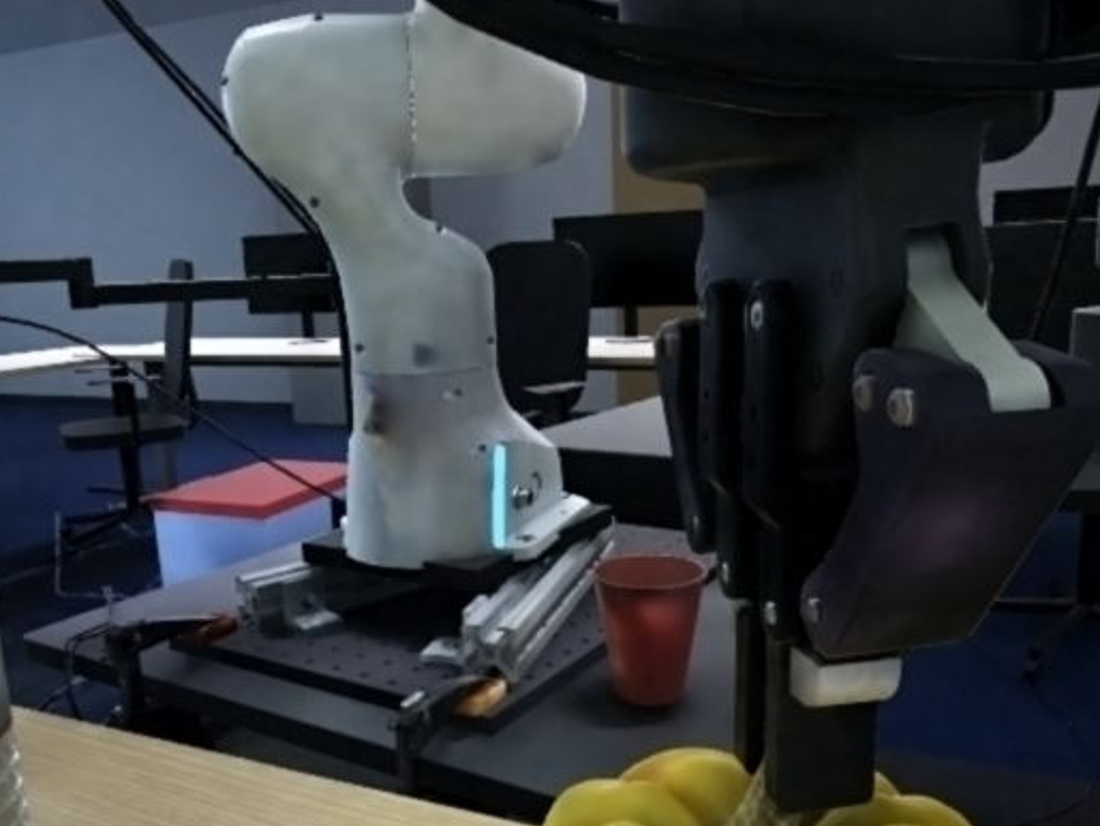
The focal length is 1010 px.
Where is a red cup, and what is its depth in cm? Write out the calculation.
Pixel: (643, 651)
Opposite edges: (649, 554), (649, 706)
Span in pixels = 706 − 554 = 152 px
Real span ≈ 10.3 cm
Distance from the camera = focal length × real span ÷ span in pixels = 1010 × 10.3 ÷ 152 = 68.4 cm
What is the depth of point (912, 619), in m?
0.166
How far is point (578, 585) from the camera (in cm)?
81.2
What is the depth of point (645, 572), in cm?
69.0
